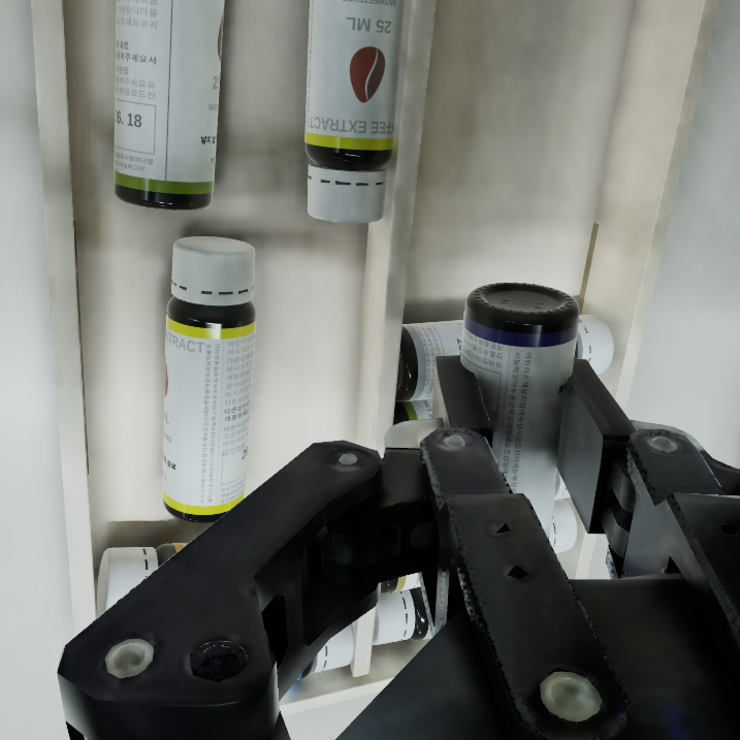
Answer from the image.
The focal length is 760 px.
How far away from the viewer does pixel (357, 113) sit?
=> 18.9 centimetres
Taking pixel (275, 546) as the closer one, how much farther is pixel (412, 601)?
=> 16.3 centimetres
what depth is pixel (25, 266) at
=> 19.7 centimetres
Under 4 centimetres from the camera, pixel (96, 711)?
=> no
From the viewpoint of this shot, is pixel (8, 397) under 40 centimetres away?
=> yes
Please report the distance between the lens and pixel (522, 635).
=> 8.1 centimetres
